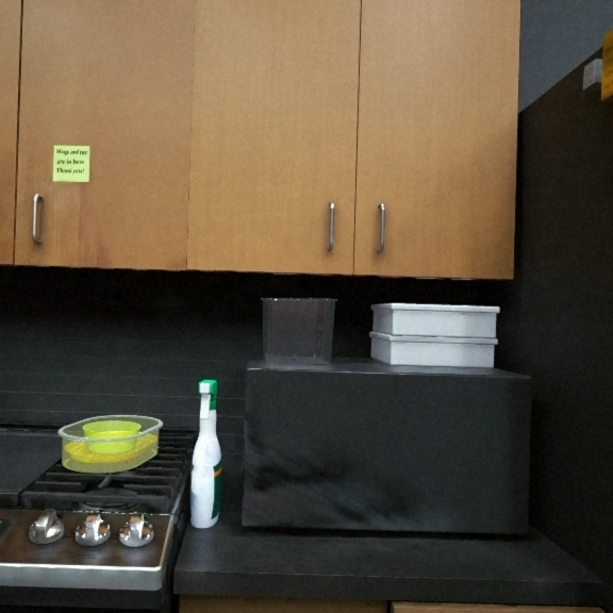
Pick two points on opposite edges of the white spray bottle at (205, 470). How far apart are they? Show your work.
True size ~ 28.5 cm
Edges: (205, 380), (205, 527)
Size in pixels = 527 - 380 = 147 px
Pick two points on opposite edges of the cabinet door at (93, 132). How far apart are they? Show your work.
True size ~ 36.5 cm
Edges: (19, 130), (190, 135)
Size in pixels = sqrt((190 - 19)**2 + (135 - 130)**2) = 171 px
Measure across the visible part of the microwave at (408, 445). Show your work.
True size ~ 53.9 cm
Edges: (243, 440), (529, 449)
Size in pixels = sqrt((529 - 243)**2 + (449 - 440)**2) = 286 px
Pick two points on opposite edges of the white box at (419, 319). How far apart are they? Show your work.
True size ~ 28.0 cm
Edges: (373, 318), (495, 322)
Size in pixels = sqrt((495 - 373)**2 + (322 - 318)**2) = 122 px
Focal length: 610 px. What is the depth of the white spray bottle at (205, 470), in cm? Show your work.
Distance from the camera = focal length * true size / size in pixels = 610 * 28.5 / 147 = 118.3 cm
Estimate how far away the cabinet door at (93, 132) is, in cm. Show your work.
Distance from the camera = focal length * true size / size in pixels = 610 * 36.5 / 171 = 130.2 cm
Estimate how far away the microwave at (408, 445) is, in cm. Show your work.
Distance from the camera = focal length * true size / size in pixels = 610 * 53.9 / 286 = 115.0 cm
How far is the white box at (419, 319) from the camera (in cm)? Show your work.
Distance from the camera = focal length * true size / size in pixels = 610 * 28.0 / 122 = 140.0 cm
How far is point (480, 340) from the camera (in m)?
1.309
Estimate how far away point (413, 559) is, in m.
1.063
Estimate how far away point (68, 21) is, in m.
1.308
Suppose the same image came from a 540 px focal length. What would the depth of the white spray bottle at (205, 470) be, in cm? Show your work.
Distance from the camera = focal length * true size / size in pixels = 540 * 28.5 / 147 = 104.7 cm
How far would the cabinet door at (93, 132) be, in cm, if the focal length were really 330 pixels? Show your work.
Distance from the camera = focal length * true size / size in pixels = 330 * 36.5 / 171 = 70.4 cm
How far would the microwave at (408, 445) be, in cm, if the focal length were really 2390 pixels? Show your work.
Distance from the camera = focal length * true size / size in pixels = 2390 * 53.9 / 286 = 450.4 cm
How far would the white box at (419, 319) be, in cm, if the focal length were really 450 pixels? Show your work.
Distance from the camera = focal length * true size / size in pixels = 450 * 28.0 / 122 = 103.3 cm
